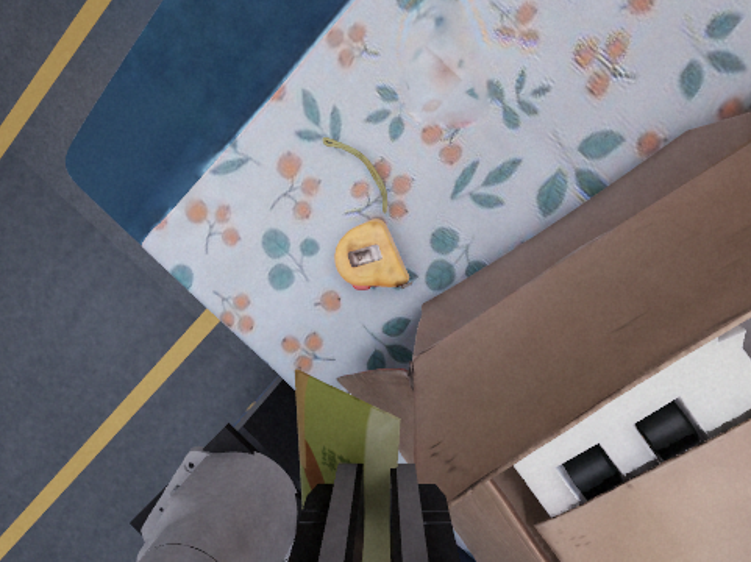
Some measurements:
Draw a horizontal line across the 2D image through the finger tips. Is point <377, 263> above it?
Yes.
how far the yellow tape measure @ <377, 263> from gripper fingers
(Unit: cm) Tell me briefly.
Distance is 37.5 cm.
